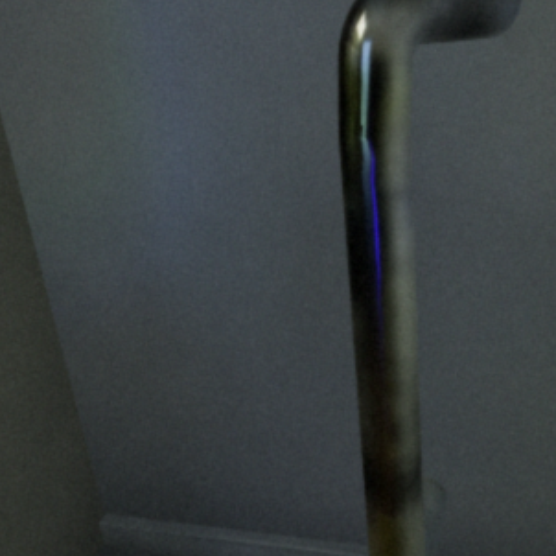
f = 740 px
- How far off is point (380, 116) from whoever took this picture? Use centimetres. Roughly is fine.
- 18 centimetres
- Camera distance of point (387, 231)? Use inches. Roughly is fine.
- 8 inches
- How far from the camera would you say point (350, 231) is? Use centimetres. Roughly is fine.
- 20 centimetres
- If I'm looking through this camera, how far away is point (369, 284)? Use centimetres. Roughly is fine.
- 20 centimetres
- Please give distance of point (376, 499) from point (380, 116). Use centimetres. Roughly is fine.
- 12 centimetres
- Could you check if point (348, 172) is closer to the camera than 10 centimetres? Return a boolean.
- false
